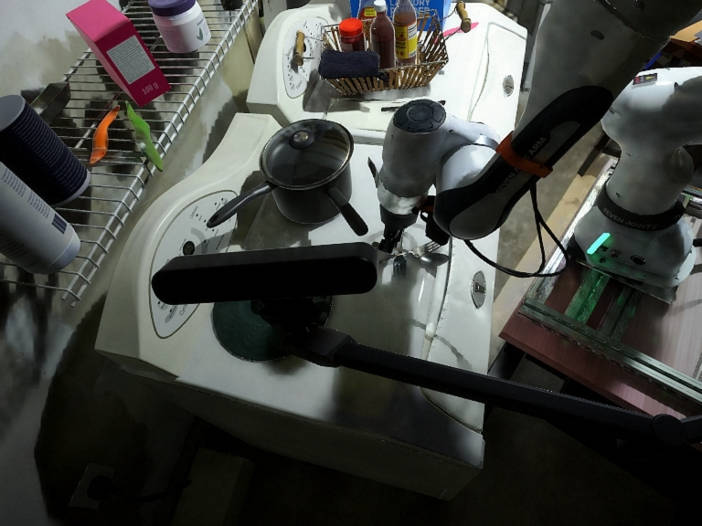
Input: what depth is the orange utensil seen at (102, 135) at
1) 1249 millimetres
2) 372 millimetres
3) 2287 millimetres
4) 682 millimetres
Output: 4
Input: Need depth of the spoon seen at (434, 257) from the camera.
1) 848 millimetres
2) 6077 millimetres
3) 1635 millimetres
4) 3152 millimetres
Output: 1
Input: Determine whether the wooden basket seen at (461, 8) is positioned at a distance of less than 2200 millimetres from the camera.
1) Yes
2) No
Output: 1
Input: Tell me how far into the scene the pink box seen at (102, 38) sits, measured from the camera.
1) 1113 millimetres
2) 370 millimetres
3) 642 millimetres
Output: 3
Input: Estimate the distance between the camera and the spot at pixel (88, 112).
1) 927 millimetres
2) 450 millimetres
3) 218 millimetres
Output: 1
